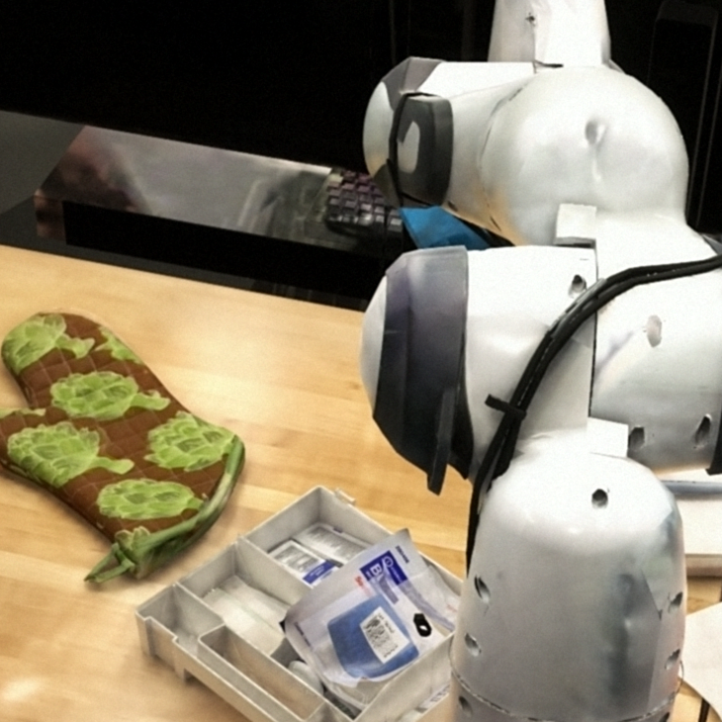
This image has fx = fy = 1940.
- The plastic packet at (379, 609) or the point at (249, 252): which one is nearer the camera?
- the plastic packet at (379, 609)
- Tell me if the point at (41, 550) is nearer to the camera than 100 cm.
- no
- distance camera the point at (302, 246)
- 237 cm
- Which is more close to camera, the point at (616, 418) or the point at (351, 496)?
- the point at (616, 418)
